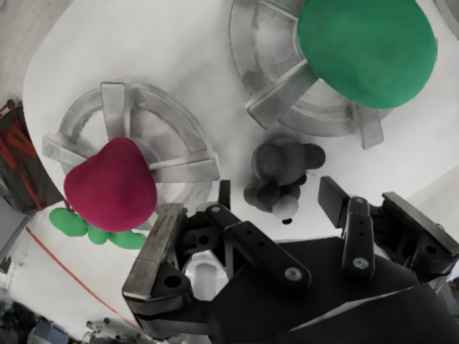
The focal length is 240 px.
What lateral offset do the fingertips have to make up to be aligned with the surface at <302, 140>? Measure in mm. 20 mm right
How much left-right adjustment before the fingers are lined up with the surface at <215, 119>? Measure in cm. 4.2 cm left
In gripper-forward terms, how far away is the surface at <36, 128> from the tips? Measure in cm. About 0.6 cm
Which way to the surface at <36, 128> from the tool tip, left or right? Left
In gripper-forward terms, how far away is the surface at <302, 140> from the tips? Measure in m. About 0.007 m
